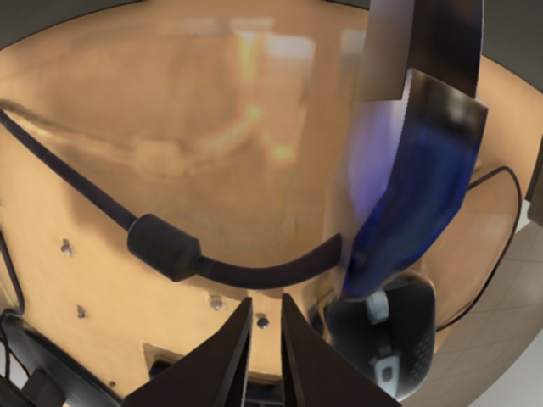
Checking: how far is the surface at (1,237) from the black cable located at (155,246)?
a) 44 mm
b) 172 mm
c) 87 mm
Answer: b
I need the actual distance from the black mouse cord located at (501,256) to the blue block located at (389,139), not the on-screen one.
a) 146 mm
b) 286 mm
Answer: a
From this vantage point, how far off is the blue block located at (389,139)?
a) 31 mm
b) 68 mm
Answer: a
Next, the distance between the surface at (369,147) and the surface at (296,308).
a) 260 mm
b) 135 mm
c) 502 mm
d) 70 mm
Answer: d
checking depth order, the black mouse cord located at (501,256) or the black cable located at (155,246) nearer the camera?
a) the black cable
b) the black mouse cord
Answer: a
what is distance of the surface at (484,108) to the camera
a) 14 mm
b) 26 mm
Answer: b
